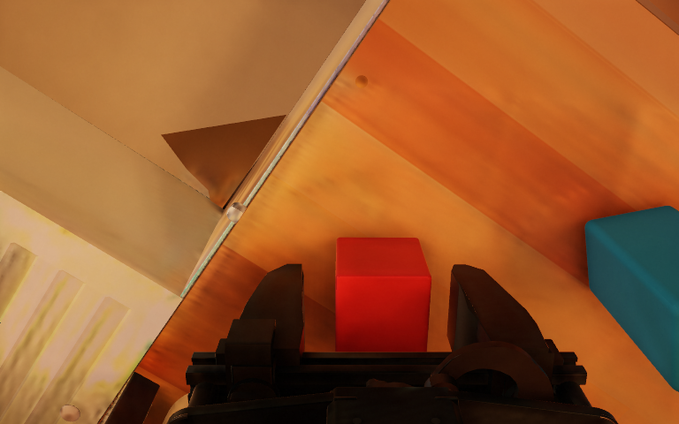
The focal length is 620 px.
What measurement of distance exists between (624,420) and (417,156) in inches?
5.27

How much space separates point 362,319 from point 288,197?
0.048 meters

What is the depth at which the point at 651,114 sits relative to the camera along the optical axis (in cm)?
19.6

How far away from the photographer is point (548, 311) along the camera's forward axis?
22.1cm

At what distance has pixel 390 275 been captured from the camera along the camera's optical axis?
0.182m

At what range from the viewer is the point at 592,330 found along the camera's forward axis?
8.79 inches

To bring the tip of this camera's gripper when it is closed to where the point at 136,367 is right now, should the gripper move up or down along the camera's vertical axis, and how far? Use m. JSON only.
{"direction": "down", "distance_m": 0.030}

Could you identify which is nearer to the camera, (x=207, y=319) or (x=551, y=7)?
(x=551, y=7)

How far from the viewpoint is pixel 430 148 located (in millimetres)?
200

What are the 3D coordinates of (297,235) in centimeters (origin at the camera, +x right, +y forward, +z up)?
(-1.4, 21.0, -0.8)

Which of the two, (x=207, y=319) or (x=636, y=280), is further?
(x=207, y=319)

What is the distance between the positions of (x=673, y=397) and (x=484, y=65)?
0.147 metres

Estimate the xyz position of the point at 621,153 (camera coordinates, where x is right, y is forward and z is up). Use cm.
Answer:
(9.1, 20.1, 1.9)

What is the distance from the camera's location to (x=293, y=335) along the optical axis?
6.23 inches

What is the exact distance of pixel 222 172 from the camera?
0.978 ft

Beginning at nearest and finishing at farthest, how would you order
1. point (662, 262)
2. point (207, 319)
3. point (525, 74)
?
point (662, 262)
point (525, 74)
point (207, 319)

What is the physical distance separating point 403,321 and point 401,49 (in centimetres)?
8.3

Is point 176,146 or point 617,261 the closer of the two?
point 617,261

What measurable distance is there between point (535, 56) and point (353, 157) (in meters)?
0.064

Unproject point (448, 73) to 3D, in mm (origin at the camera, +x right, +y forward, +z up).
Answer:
(34, 192, 43)

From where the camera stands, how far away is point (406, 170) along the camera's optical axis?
0.665ft

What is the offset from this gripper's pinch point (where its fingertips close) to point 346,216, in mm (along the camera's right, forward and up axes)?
(-10, 9, 26)

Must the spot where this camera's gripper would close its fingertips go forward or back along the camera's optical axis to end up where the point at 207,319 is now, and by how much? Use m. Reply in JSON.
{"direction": "forward", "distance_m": 0.022}

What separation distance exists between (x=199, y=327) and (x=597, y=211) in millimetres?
144

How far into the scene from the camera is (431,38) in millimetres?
188

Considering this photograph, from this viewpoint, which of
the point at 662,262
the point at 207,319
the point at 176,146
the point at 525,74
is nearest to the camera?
the point at 662,262

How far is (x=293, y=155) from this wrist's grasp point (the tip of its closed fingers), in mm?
54
